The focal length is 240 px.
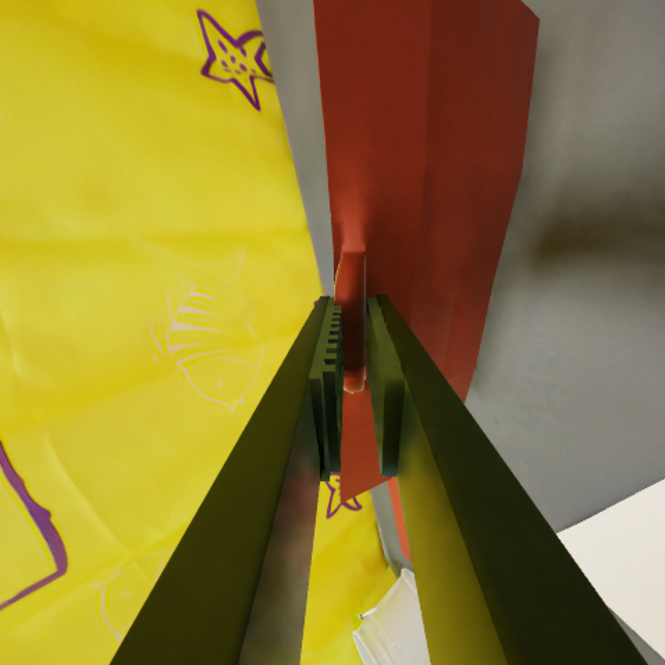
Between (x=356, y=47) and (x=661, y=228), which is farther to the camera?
(x=661, y=228)

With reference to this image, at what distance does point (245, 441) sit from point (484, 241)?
13.9cm

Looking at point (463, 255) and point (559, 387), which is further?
point (559, 387)

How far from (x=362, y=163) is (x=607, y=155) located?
0.466ft

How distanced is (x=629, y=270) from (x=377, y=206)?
149 millimetres

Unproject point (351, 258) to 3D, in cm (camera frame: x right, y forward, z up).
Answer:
(0.6, 7.3, 2.2)

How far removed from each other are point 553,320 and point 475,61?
0.480 feet

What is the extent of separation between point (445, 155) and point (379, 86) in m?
0.033

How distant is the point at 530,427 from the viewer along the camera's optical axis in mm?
186

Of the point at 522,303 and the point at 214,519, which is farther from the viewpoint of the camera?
the point at 522,303

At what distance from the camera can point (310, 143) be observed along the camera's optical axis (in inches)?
11.34

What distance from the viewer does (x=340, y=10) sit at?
0.196 ft

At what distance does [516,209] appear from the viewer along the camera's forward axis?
0.502ft

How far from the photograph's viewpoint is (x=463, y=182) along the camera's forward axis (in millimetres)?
97

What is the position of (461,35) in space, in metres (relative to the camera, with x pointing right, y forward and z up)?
(0.042, 0.078, 0.096)

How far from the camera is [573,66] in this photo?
11.9 centimetres

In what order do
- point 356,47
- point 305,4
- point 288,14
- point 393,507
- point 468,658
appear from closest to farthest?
point 468,658 → point 356,47 → point 305,4 → point 288,14 → point 393,507

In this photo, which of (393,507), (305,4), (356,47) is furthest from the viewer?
(393,507)

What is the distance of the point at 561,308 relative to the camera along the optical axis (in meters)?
0.150

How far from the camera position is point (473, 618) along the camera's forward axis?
1.7 centimetres

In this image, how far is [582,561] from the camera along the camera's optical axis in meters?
0.182

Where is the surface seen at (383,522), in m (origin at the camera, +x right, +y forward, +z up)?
(0.092, 0.433, -0.339)

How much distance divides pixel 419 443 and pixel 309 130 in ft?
1.172
